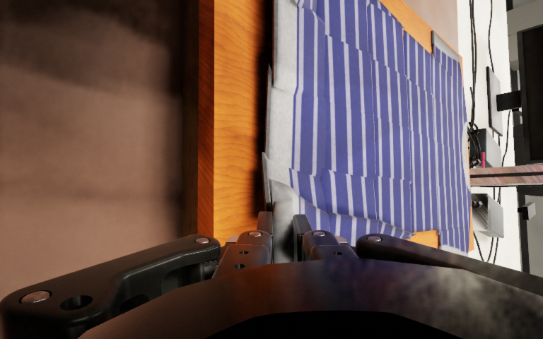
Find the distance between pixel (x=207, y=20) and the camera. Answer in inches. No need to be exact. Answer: About 8 in.
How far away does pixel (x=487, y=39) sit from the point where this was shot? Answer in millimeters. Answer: About 1123 mm.
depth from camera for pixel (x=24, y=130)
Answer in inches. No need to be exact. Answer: About 8 in.
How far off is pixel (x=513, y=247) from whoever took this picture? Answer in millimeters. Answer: About 1196 mm.
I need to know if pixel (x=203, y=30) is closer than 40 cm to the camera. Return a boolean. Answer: True
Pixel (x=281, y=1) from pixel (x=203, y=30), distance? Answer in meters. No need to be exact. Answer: About 0.06 m.
